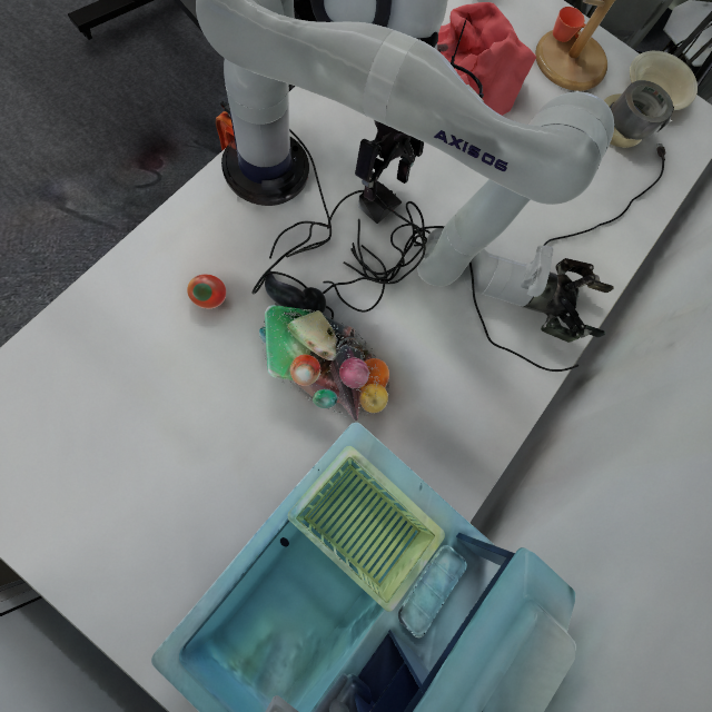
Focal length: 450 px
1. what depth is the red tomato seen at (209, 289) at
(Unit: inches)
29.0 inches
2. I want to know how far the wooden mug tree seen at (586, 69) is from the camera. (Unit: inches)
39.0 inches
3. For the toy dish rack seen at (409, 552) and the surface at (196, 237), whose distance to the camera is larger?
the surface at (196, 237)
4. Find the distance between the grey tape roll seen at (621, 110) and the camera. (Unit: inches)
36.2 inches
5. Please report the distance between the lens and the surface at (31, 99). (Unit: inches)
65.0 inches
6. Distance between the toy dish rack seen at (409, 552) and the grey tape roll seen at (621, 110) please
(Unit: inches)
37.3 inches
